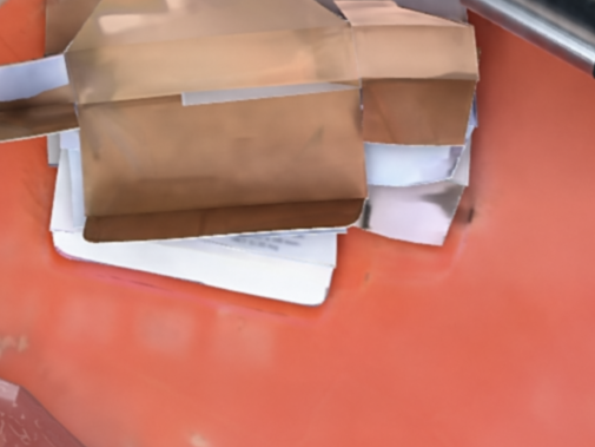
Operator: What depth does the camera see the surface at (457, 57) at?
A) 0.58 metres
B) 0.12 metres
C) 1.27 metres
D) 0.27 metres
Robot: C
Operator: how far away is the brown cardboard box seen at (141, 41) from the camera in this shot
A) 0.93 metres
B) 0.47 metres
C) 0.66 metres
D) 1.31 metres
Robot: D
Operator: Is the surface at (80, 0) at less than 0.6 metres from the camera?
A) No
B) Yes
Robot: A
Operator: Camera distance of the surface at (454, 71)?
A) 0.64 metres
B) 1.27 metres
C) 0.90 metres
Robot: B
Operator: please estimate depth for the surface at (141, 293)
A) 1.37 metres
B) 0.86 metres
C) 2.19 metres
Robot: A
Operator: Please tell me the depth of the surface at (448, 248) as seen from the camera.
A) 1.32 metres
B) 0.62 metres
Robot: A
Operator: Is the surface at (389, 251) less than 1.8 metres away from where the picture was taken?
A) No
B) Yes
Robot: B
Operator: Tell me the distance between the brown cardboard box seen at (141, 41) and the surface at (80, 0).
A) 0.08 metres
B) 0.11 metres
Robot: A
